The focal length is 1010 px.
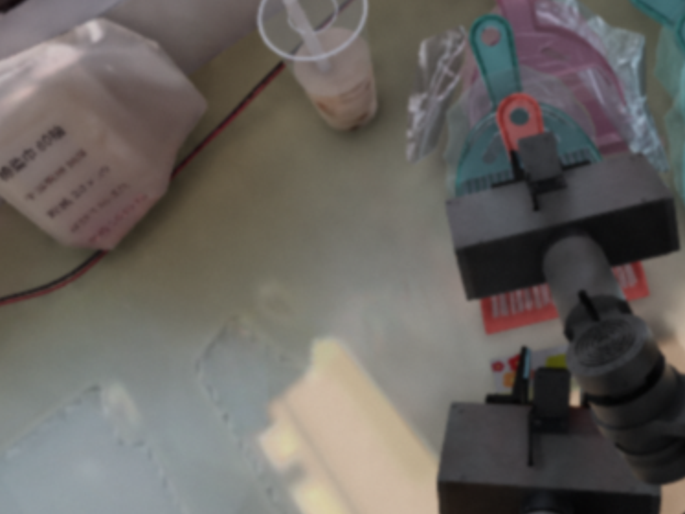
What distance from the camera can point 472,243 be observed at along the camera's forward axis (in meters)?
0.69

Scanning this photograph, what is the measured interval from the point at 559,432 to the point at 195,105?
17.36 inches

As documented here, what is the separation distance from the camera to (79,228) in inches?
35.77

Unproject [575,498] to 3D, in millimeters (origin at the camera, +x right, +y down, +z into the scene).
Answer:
(159, 164, 674)

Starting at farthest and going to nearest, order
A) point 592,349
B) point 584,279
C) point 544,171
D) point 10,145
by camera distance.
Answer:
point 10,145
point 544,171
point 584,279
point 592,349

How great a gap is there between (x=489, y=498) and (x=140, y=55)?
48.3 centimetres

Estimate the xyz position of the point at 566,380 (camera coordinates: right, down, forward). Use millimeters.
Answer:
(163, 90, 722)

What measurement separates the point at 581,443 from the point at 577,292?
15.4cm

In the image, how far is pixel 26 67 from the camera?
2.813 ft

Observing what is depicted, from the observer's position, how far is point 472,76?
2.918 feet

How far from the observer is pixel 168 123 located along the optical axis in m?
0.92

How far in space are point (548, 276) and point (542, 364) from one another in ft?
0.64

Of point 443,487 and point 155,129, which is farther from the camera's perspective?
point 155,129

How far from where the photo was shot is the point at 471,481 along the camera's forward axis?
27.02 inches

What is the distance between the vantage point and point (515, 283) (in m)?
0.70

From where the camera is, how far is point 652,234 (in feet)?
2.24

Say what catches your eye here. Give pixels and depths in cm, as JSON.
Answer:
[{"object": "milk tea cup", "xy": [342, 65], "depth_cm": 83.0}, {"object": "whitish bag", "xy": [83, 134], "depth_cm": 88.9}]

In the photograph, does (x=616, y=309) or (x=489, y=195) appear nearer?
(x=616, y=309)
